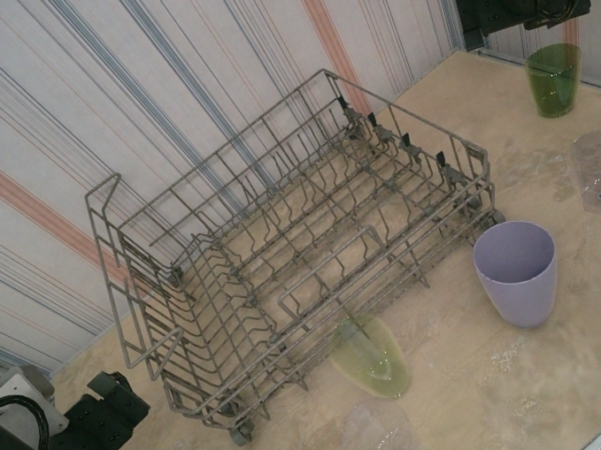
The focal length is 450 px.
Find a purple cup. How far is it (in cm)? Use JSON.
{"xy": [509, 250], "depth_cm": 54.9}
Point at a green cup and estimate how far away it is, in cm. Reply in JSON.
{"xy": [358, 355], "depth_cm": 58.4}
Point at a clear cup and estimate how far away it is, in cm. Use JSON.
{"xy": [374, 428], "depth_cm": 53.2}
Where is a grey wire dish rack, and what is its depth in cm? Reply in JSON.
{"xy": [494, 218], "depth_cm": 63.9}
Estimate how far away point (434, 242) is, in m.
0.70
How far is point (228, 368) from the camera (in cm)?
72.7
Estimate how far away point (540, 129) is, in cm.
74.7
